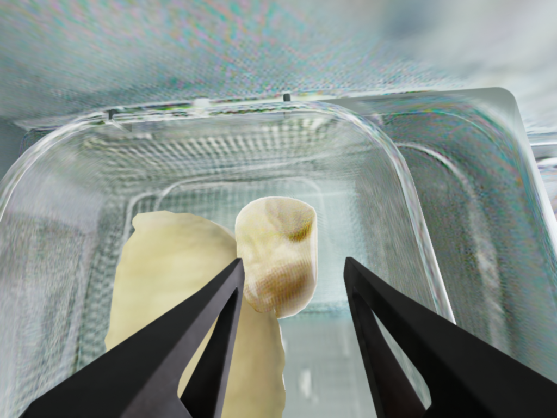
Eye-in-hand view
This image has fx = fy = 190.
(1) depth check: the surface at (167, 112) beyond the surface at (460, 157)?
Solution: no
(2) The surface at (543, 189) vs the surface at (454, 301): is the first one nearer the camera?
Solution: yes
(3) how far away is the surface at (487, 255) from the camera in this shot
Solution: 129 mm
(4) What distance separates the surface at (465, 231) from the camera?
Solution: 142 mm
